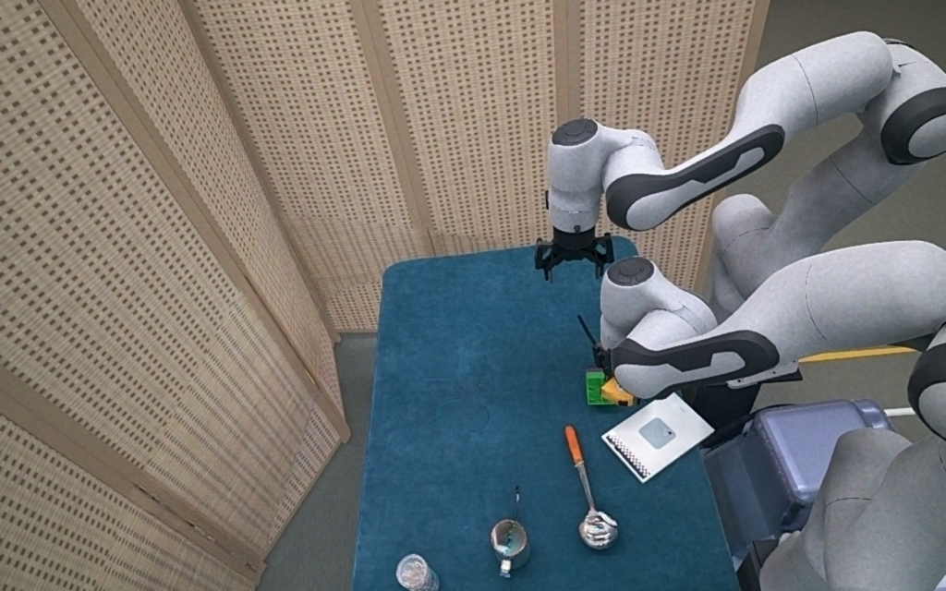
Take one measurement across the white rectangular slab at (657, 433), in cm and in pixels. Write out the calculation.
Physical span ≈ 12.6 cm
Edge pixels: (640, 410), (676, 459)
Span in the image = √((676 - 640)² + (459 - 410)²) = 61 px
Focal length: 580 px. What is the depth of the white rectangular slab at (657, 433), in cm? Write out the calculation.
Depth = focal length × physical span / span in the image = 580 × 12.6 / 61 = 119.8 cm
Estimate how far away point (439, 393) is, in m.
1.381
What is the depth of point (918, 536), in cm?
64.4
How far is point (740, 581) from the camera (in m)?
1.138
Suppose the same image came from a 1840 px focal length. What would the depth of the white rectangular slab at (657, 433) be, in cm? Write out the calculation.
Depth = focal length × physical span / span in the image = 1840 × 12.6 / 61 = 380.1 cm
